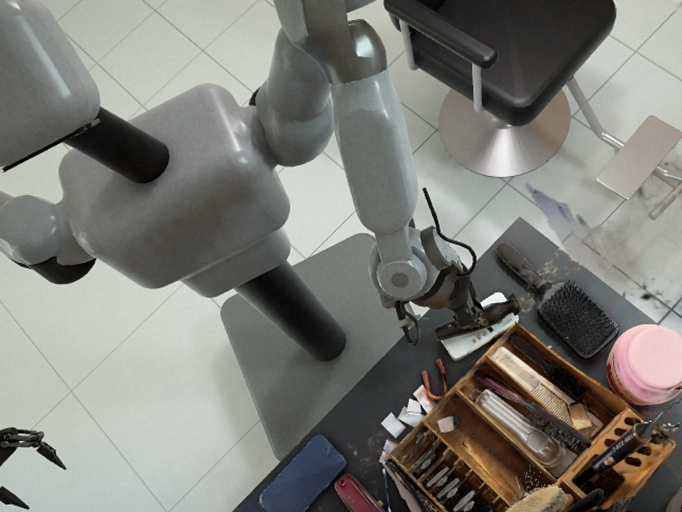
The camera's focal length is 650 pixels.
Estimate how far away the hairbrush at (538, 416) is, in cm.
109.5
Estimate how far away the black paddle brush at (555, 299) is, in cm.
114.6
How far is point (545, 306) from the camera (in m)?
1.164
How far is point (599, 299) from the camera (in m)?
1.171
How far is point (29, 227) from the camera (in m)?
0.978
